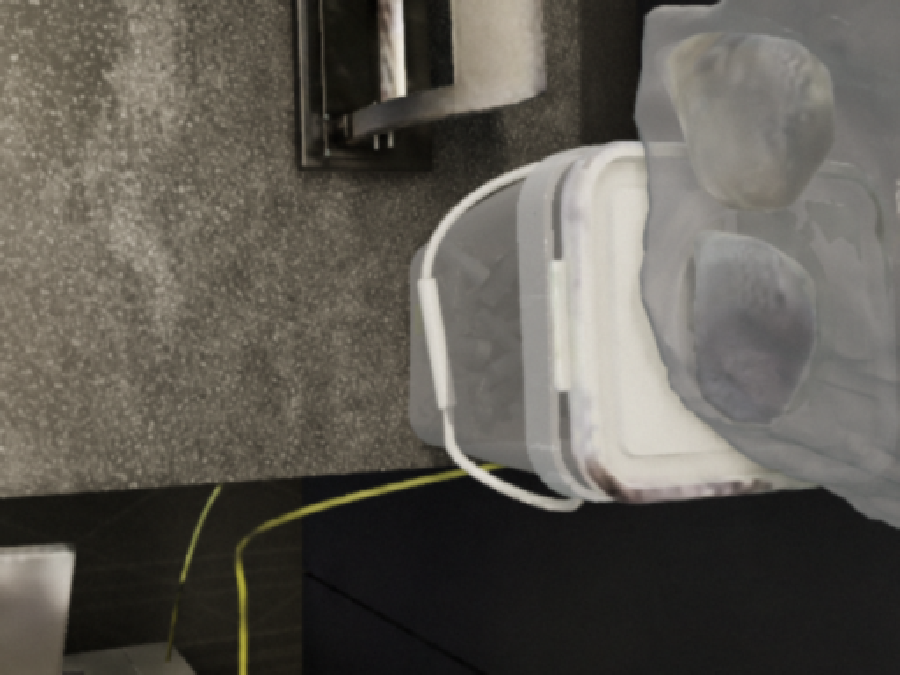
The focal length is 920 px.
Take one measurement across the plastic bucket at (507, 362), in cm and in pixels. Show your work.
Actual size ≈ 20.4 cm
Edges: (498, 177), (512, 497)
Size in pixels = √((512 − 498)² + (497 − 177)²) = 320 px
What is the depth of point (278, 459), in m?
0.63
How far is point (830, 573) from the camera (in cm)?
61.2
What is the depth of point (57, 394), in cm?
56.4
